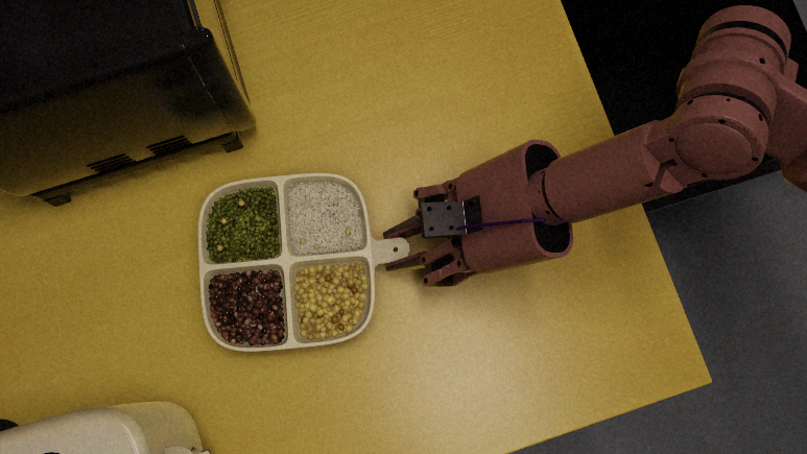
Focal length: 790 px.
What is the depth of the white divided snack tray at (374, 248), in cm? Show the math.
Real size ≈ 19.6 cm
Edge pixels: (199, 270), (409, 250)
Size in the image = √((409 − 199)² + (270 − 250)²) = 211 px
Depth = focal length × real size / size in the image = 790 × 19.6 / 211 = 73.4 cm
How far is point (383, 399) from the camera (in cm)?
73.8
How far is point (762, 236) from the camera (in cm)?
151.5
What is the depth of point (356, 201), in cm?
75.8
